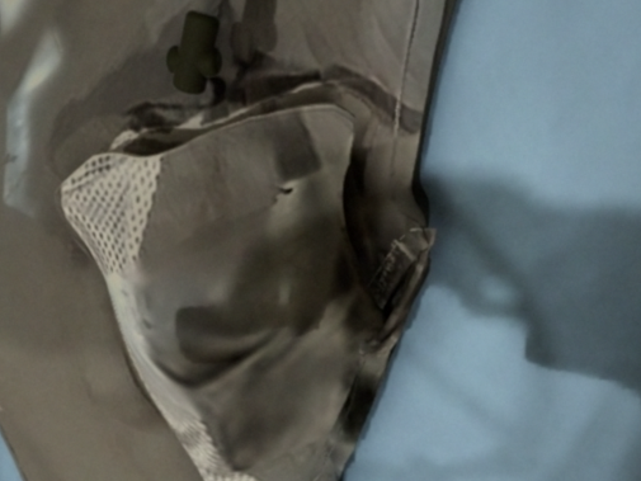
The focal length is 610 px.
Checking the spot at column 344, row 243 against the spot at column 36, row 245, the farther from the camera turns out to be the spot at column 36, row 245.
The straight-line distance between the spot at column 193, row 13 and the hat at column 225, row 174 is 4.2 cm.
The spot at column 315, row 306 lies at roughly 18.0 cm from the camera.
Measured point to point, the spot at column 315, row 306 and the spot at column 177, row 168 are 5.7 cm apart.
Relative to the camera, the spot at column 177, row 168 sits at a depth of 16.6 cm.
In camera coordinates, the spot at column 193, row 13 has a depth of 15.1 cm.
